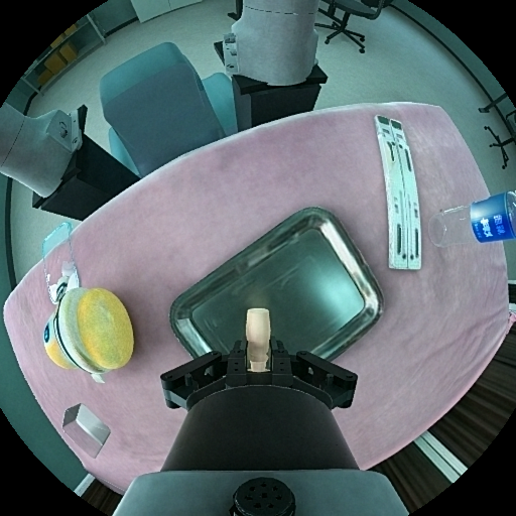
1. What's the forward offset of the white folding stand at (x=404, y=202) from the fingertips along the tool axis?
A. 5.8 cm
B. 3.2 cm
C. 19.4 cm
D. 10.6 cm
A.
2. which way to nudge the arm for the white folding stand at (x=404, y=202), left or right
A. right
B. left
A.
